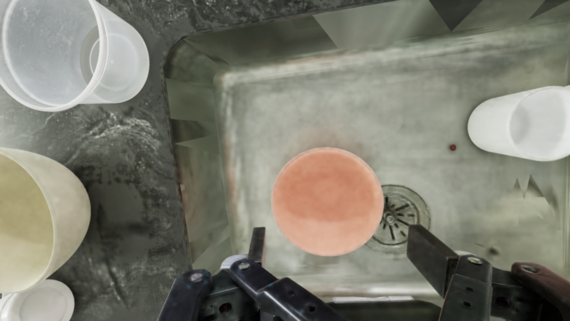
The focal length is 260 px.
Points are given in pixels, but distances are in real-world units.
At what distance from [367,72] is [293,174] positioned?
187mm

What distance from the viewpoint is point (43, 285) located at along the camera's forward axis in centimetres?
31.7

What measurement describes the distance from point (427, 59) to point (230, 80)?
0.296 meters

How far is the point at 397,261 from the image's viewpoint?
0.417m

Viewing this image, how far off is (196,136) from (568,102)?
437mm

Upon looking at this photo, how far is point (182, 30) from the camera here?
10.83 inches

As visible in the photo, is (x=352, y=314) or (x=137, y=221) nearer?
(x=352, y=314)

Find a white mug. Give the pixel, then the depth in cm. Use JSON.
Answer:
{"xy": [519, 128], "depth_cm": 35.9}

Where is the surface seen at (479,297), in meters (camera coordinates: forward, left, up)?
(0.084, -0.063, -0.044)

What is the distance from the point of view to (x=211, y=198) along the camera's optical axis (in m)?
0.374

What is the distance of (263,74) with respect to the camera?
0.407 m

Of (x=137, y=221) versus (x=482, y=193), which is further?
(x=482, y=193)

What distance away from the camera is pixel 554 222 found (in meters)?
0.370

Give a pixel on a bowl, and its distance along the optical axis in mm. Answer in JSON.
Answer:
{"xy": [315, 188], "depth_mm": 417}

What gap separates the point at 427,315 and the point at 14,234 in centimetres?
43.4

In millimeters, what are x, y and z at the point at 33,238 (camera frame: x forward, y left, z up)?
(315, 306, -94)

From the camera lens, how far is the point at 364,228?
1.195 feet

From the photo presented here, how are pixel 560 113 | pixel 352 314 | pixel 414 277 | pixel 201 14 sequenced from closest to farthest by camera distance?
1. pixel 352 314
2. pixel 201 14
3. pixel 560 113
4. pixel 414 277

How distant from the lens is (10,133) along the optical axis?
1.071 ft
